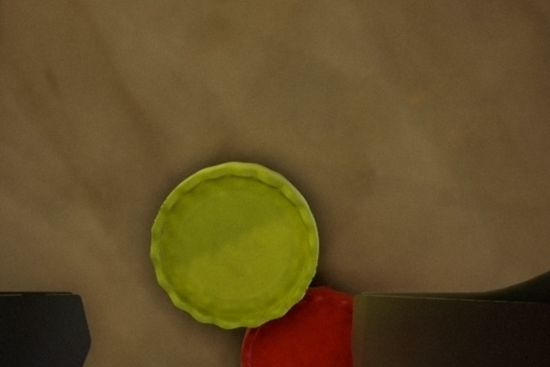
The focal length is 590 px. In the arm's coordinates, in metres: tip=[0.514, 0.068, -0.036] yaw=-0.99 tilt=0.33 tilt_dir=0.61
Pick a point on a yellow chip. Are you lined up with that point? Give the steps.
Yellow chip: at (247, 233)
Spot straight below the gripper: (229, 285)
Offset right in the picture ≈ 0.004 m
Offset up in the picture ≈ 0.011 m
Picture right, in the arm's axes = (cos(yaw), sin(yaw)) = (cos(-0.99), sin(-0.99)) = (0.549, -0.836)
Picture up, in the arm's axes = (-sin(yaw), cos(yaw)) = (0.836, 0.549)
Move = offset right × picture right + offset up × picture up = 0.004 × (0.549, -0.836) + 0.011 × (0.836, 0.549) = (0.011, 0.003) m
Goal = tip + move = (0.514, 0.068) + (0.011, 0.003) = (0.525, 0.071) m
Length of the move = √(0.011² + 0.003²) = 0.011 m
Lined up (within 0.02 m)? 0.011 < 0.02, so yes
